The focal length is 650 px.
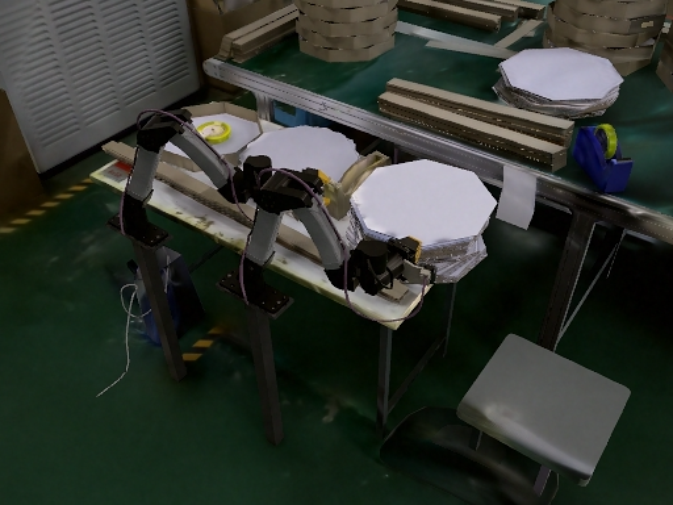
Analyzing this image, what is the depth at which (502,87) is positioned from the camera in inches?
82.58

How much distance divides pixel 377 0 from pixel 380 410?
4.645 ft

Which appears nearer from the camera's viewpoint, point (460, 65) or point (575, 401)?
point (575, 401)

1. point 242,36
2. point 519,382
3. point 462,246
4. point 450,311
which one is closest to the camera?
point 462,246

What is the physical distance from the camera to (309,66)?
2382 mm

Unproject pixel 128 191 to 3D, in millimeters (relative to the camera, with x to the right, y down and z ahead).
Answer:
(-581, -171, 1804)

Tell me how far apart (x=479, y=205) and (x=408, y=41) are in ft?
3.587

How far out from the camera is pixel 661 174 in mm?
1833

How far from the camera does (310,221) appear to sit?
143.5 centimetres

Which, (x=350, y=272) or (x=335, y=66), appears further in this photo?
(x=335, y=66)

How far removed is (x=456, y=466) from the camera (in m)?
1.959

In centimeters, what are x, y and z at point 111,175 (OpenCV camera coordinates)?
(-74.9, -25.5, 214.9)

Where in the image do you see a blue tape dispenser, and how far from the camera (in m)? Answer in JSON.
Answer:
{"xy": [594, 154], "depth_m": 1.783}

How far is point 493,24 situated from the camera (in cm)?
256.0

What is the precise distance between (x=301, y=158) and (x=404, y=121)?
34.8 cm

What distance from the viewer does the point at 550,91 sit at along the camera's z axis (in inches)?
80.01

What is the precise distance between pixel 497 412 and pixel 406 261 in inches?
21.20

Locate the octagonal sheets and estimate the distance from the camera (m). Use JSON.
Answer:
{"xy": [506, 92], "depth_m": 2.092}

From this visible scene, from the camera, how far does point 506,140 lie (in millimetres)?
1874
